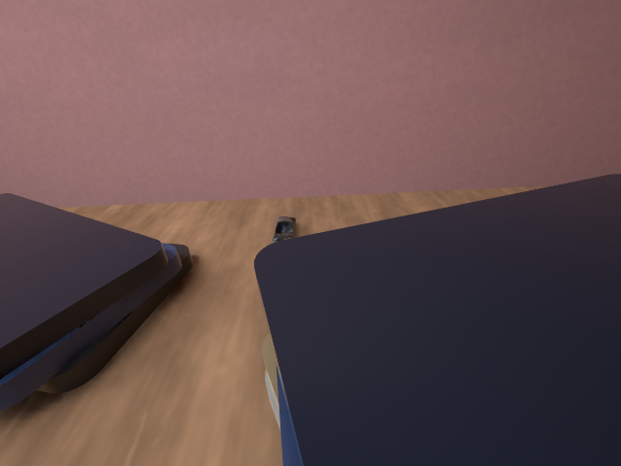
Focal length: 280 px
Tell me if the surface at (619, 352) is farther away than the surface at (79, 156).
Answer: No
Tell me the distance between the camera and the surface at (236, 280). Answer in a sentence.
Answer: That's 4.9 in.
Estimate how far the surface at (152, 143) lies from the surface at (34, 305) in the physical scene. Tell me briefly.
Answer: Roughly 5.7 in in a straight line.
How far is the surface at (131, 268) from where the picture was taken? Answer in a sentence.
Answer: The camera is 3.8 in from the surface at (131, 268).
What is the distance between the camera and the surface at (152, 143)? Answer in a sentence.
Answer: I'd estimate 7.7 in.
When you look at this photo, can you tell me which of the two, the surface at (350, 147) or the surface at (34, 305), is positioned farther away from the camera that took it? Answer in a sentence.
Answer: That's the surface at (350, 147).
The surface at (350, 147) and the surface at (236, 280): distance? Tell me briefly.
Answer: About 4.7 in, straight-line.
